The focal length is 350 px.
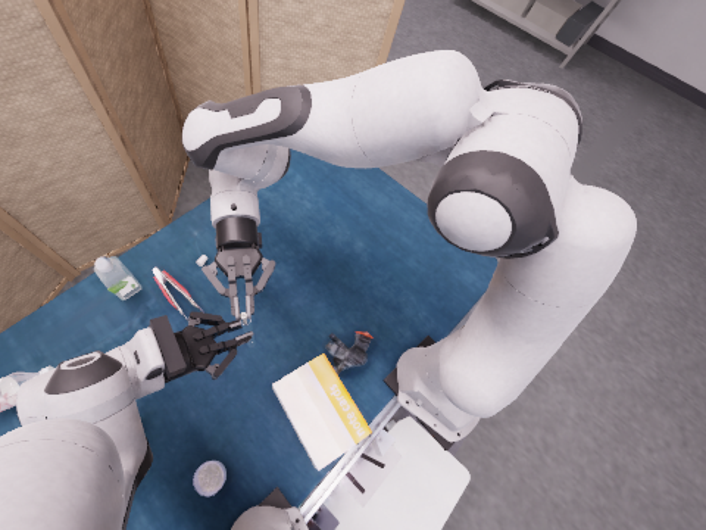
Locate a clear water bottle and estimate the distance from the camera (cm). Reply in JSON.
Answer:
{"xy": [3, 389], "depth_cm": 62.4}

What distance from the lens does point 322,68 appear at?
1.169 meters

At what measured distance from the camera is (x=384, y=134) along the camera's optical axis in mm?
377

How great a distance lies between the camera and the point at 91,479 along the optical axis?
192mm

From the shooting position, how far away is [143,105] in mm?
1254

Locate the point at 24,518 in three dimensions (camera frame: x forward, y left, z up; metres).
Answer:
(0.145, 0.154, -0.119)

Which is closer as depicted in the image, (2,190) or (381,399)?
(381,399)

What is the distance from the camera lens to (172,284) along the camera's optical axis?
831 mm

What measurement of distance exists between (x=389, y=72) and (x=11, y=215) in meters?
1.390

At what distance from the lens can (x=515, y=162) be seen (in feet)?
1.024

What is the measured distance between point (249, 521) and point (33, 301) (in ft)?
4.460

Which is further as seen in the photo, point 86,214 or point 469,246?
point 86,214

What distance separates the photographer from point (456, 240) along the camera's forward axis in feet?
1.160

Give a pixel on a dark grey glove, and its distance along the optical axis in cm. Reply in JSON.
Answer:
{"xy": [341, 358], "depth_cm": 84.9}

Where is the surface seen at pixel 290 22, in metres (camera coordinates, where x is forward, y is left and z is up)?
(1.040, 0.195, 0.730)

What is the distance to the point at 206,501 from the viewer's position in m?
0.684

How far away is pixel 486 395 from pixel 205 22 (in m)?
1.349

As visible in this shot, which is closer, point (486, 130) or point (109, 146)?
point (486, 130)

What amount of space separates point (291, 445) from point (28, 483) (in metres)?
0.667
